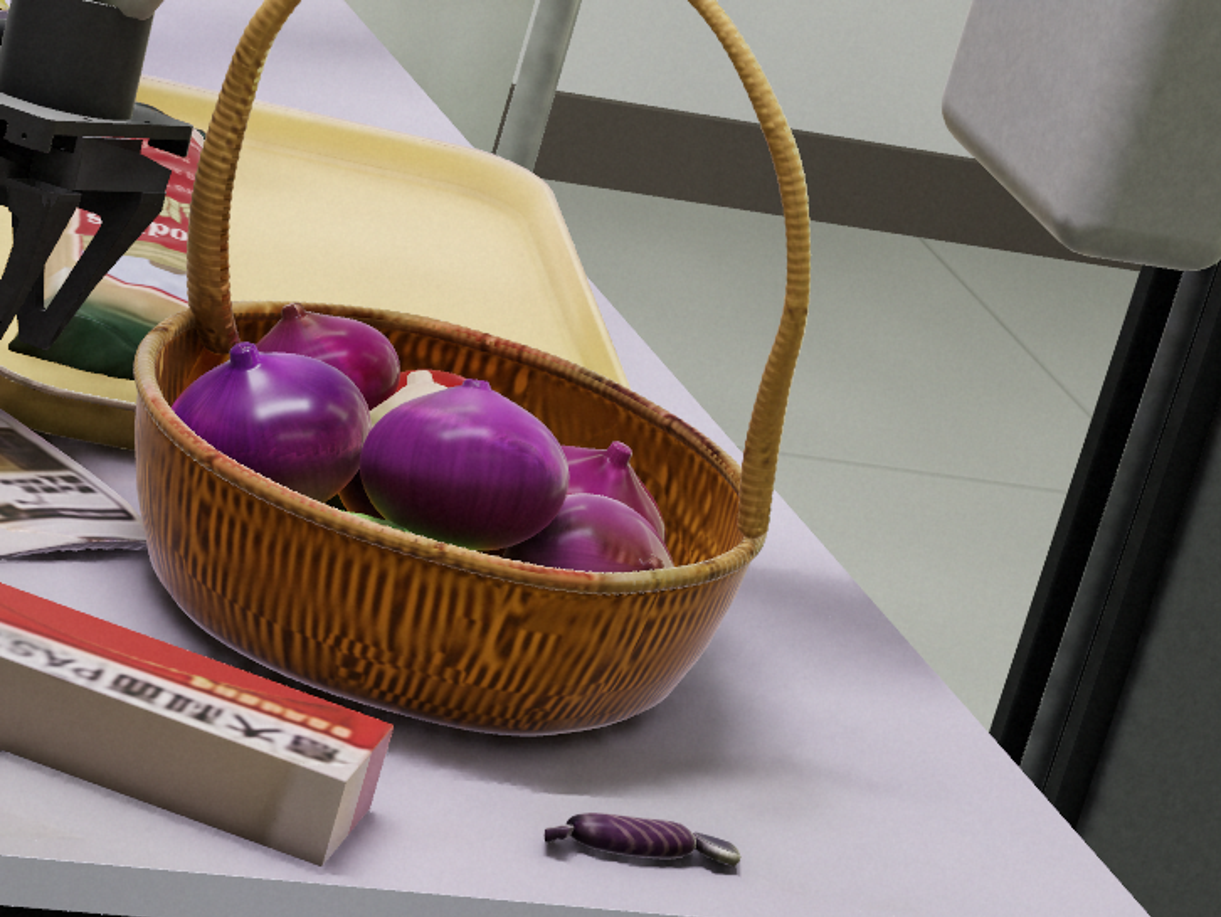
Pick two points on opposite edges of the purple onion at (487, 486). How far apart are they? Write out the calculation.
Real size ≈ 7.5 cm
Opposite edges: (385, 414), (544, 527)
Size in the image = √((544 − 385)² + (527 − 414)²) = 195 px
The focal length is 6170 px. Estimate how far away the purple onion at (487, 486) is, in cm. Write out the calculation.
Distance from the camera = focal length × real size ÷ size in the image = 6170 × 7.5 ÷ 195 = 237.3 cm
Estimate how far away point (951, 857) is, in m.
2.436
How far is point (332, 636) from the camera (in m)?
2.368
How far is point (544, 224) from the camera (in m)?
2.951
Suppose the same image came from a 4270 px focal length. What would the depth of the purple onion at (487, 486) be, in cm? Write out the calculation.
Distance from the camera = focal length × real size ÷ size in the image = 4270 × 7.5 ÷ 195 = 164.2 cm
